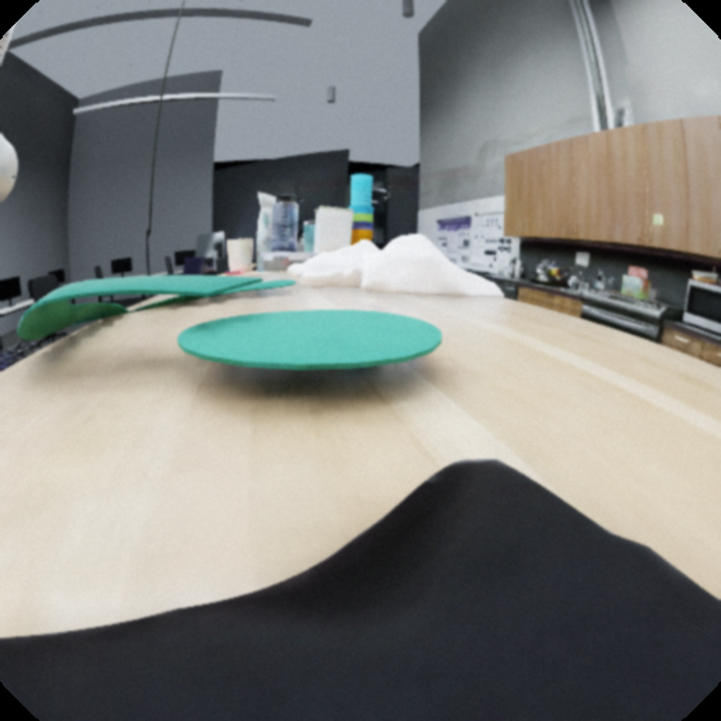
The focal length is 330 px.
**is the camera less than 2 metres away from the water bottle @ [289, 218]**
Yes

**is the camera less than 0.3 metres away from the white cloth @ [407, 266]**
No

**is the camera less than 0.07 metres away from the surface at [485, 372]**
No

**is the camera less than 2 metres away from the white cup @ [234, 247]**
Yes

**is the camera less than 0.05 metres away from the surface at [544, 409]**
No

